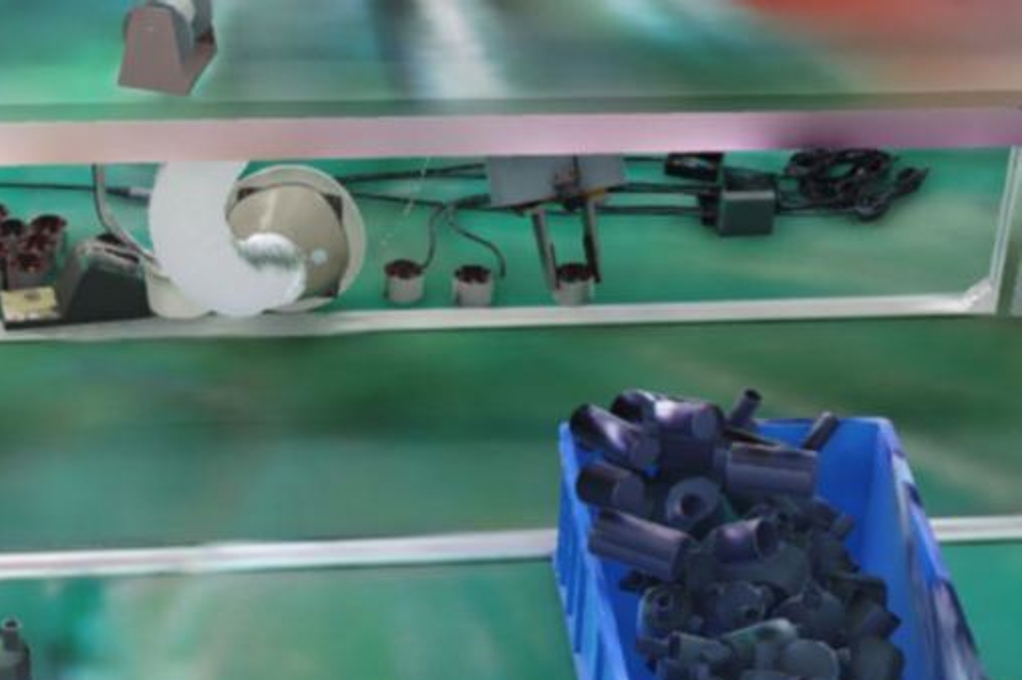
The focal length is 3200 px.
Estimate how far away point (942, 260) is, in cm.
381.3
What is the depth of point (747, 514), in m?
3.132
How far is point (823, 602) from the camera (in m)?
3.010
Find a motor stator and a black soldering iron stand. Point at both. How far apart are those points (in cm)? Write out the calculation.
Motor stator: pixel (578, 278), depth ≈ 359.5 cm
Black soldering iron stand: pixel (95, 268), depth ≈ 358.8 cm
Gap in the image plane ≈ 54.2 cm
Depth gap = 359.5 - 358.8 = 0.7 cm
Straight-line distance = √(gap in the image plane² + depth gap²) = √(54.2² + 0.7²) = 54.2 cm
